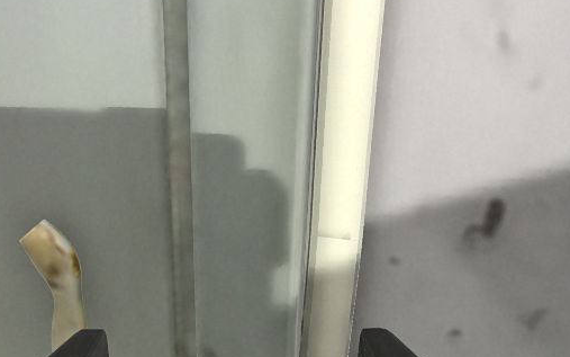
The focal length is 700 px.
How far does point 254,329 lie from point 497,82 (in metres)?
0.066

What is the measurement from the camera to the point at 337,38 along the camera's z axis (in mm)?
121

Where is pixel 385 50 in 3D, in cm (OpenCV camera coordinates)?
(1.9, -2.4, 13.4)

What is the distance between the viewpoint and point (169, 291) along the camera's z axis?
16.4 cm

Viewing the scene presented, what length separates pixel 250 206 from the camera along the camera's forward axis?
0.127m

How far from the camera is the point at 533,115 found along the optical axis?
135mm

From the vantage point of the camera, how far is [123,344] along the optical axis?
0.174 m

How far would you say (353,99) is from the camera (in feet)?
0.411

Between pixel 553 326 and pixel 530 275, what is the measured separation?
1.4 centimetres

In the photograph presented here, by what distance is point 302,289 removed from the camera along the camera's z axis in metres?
0.146

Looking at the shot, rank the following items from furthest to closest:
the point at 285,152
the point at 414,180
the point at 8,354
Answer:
the point at 8,354 → the point at 414,180 → the point at 285,152

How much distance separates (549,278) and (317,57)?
0.068 m

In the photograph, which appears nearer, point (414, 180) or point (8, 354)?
point (414, 180)

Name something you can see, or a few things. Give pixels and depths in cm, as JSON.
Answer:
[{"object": "bent cream stick", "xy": [69, 275], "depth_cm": 15.9}, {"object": "long thin strip", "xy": [347, 128], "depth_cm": 12.8}]

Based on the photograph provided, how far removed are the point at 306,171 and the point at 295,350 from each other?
0.039m

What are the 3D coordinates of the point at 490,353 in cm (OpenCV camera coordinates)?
(4.6, 3.9, 16.0)

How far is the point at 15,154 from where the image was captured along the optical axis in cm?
15.5

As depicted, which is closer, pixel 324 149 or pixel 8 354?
pixel 324 149
